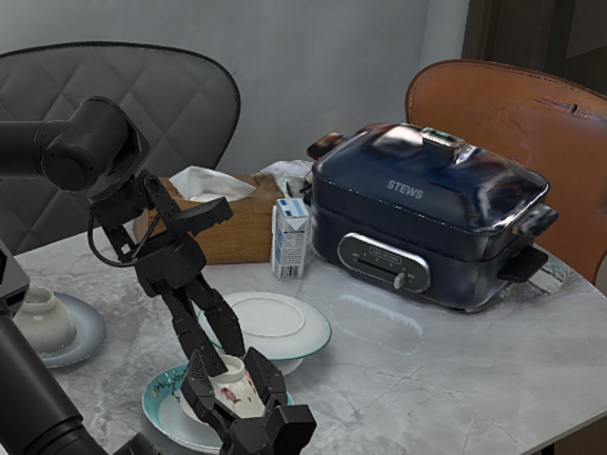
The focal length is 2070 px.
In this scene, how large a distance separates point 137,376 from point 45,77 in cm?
74.7

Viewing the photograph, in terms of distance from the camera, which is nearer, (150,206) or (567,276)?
(150,206)

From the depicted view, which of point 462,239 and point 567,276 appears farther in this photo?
point 567,276

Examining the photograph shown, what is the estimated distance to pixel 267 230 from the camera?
314.0cm

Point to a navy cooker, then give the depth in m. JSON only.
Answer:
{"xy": [340, 196], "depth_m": 3.095}

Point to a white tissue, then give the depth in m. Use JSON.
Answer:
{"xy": [211, 181], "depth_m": 3.147}

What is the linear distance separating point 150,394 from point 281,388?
0.284m

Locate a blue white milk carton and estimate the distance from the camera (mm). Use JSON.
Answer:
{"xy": [288, 255], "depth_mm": 3106}

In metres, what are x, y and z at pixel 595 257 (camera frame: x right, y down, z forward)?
(0.496, 0.051, 3.510)

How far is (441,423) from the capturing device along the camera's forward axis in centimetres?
284.0

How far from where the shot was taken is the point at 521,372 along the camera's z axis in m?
2.972

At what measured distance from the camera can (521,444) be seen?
2815 millimetres

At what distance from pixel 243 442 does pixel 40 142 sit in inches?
19.56

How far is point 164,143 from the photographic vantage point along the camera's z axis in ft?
11.454

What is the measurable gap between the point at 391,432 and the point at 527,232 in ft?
1.363

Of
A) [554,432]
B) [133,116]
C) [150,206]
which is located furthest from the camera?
[133,116]

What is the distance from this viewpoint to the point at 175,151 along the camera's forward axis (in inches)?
137.71

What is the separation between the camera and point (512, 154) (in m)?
3.548

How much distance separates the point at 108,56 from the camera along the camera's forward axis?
3.463 m

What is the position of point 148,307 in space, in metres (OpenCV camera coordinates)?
(-0.227, 0.116, 3.027)
